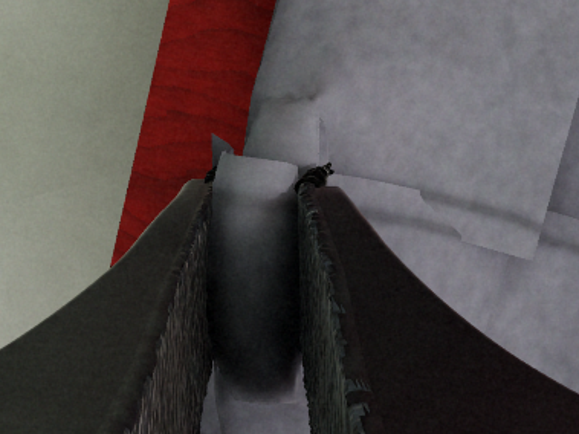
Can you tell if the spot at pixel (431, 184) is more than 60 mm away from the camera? Yes
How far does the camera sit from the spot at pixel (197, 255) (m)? 0.09 m from the camera.
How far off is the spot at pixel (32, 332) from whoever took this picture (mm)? Around 69 mm.
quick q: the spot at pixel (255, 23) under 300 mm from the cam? Yes
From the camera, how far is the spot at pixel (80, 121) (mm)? Roughly 283 mm.
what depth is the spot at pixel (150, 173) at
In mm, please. Estimated at 194 mm.
